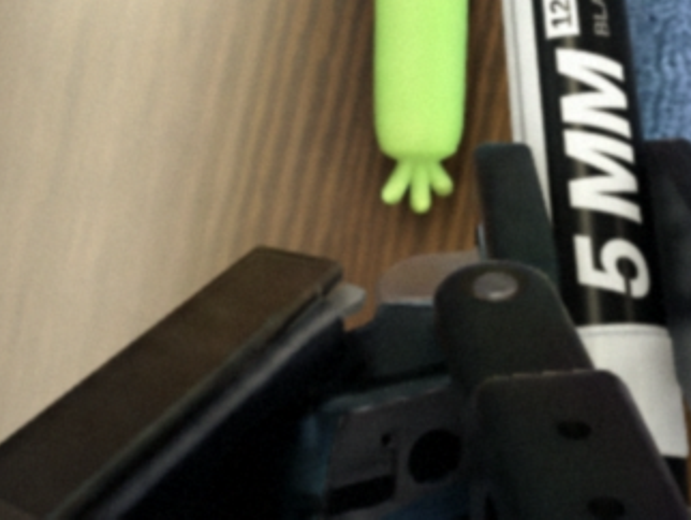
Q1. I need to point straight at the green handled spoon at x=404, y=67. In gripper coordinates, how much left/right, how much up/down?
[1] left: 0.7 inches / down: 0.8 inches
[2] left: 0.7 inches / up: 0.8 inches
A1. [1] left: 0.7 inches / down: 0.8 inches

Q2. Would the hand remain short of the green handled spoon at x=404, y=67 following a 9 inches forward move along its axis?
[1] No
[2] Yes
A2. [1] No

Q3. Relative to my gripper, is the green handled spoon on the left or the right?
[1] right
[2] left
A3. [2] left

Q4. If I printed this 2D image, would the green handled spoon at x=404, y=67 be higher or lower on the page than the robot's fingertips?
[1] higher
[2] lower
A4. [1] higher

